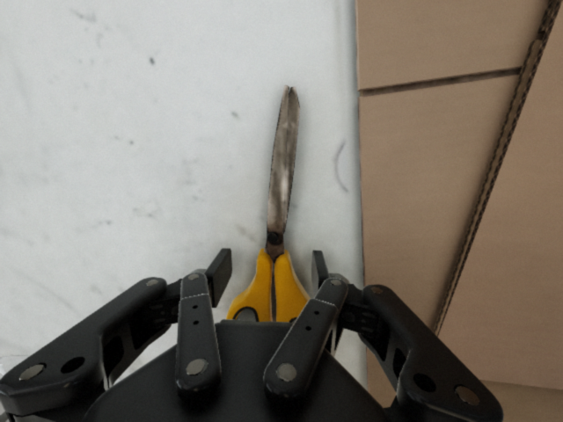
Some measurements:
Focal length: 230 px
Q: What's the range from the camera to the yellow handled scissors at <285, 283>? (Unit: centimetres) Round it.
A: 16 cm
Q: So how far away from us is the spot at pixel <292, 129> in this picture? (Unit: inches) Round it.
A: 5 in
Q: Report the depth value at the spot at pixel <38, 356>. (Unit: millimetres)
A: 72 mm
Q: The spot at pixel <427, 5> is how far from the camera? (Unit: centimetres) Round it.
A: 12 cm
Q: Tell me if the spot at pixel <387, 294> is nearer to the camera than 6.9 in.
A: yes
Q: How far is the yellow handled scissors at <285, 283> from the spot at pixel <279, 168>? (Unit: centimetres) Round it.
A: 8 cm
